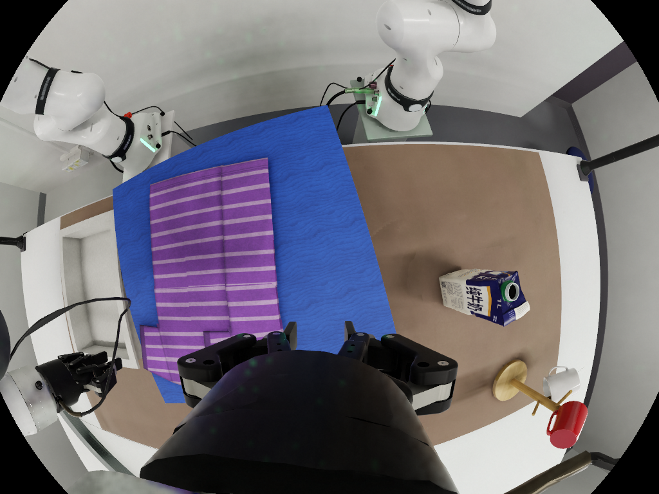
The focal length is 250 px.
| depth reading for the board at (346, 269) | 0.398 m |
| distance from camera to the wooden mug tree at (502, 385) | 0.480 m |
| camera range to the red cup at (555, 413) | 0.281 m |
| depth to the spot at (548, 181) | 0.529 m |
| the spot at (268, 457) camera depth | 0.025 m |
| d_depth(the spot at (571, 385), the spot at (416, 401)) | 0.225 m |
